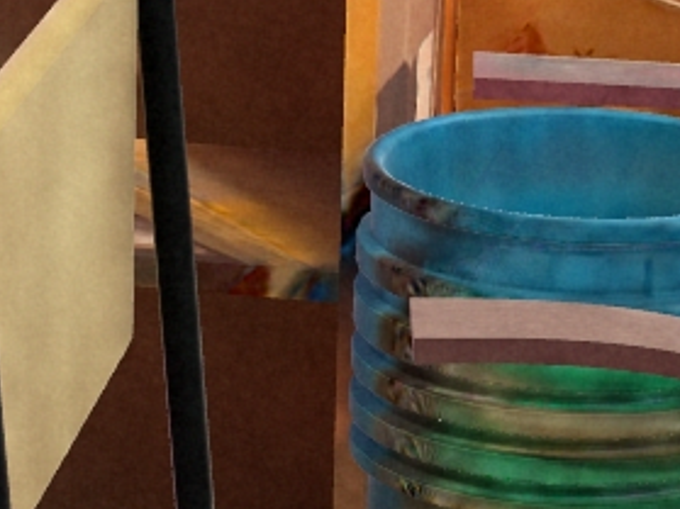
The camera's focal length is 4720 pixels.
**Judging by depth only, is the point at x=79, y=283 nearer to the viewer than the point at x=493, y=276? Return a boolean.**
True

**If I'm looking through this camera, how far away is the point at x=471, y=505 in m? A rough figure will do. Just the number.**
3.0

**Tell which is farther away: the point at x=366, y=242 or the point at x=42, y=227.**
point at x=366, y=242

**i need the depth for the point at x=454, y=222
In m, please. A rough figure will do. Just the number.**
2.9

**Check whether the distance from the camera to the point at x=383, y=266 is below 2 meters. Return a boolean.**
False

